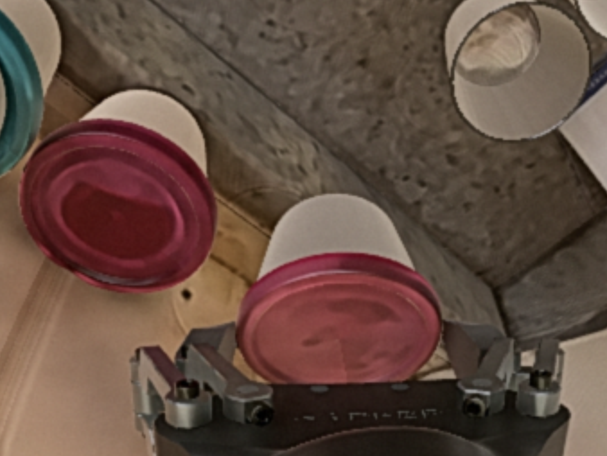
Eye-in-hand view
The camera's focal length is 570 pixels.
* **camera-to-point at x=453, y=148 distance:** 34.5cm
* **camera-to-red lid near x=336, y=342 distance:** 22.0cm
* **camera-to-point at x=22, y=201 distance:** 20.4cm
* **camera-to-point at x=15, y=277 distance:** 20.4cm
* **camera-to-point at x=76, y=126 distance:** 18.8cm
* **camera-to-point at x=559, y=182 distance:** 36.2cm
